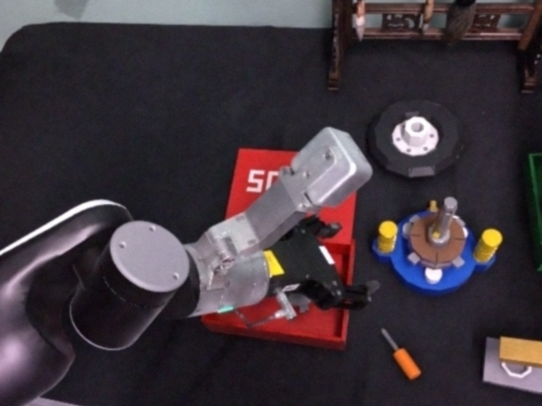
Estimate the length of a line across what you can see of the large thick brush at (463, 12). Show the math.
Physical size ≈ 3.0 cm
Endpoints: (449, 8), (473, 15)
Apparent size = √((473 - 449)² + (15 - 8)²) = 25 px
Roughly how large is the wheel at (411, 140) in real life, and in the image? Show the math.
Physical size ≈ 11.7 cm
Endpoints: (368, 145), (463, 135)
Apparent size = √((463 - 368)² + (145 - 135)²) = 96 px
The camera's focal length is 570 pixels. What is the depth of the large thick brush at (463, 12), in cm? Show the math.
Depth = focal length × physical size / apparent size = 570 × 3.0 / 25 = 68.4 cm
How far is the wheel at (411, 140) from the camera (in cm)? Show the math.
Depth = focal length × physical size / apparent size = 570 × 11.7 / 96 = 69.5 cm
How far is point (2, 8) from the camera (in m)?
0.975
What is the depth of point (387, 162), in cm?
72.3
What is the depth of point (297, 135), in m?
0.797
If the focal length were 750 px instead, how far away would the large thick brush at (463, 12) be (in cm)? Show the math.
Depth = focal length × physical size / apparent size = 750 × 3.0 / 25 = 90.0 cm
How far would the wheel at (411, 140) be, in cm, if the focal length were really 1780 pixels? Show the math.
Depth = focal length × physical size / apparent size = 1780 × 11.7 / 96 = 216.9 cm
